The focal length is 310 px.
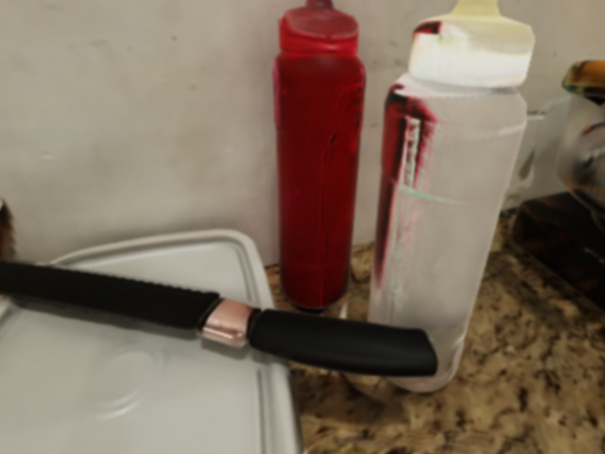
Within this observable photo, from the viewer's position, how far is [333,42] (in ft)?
0.50

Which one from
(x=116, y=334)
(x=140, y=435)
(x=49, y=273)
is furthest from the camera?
(x=49, y=273)

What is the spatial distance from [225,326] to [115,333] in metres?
0.06

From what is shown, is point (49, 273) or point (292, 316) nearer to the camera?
point (292, 316)

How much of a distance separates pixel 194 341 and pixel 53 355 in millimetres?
62

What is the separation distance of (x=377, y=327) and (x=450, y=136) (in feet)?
0.33

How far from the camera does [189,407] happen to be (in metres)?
0.16

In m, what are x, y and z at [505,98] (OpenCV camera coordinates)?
(0.077, -0.049, 0.097)

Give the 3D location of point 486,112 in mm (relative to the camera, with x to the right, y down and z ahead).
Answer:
(69, -43, 97)

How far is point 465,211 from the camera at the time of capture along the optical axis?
121mm

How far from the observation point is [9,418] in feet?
0.55

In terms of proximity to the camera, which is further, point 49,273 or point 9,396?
point 49,273

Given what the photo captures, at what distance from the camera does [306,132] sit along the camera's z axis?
0.575 ft

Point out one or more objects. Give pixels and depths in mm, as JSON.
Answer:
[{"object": "white squeeze bottle", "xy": [461, 144], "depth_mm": 106}, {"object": "black serrated knife", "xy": [327, 342], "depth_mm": 157}, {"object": "red squeeze bottle", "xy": [306, 85], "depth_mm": 160}]

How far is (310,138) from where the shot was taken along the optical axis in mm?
177

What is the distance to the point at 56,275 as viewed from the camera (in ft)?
0.72

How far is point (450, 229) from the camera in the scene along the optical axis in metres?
0.13
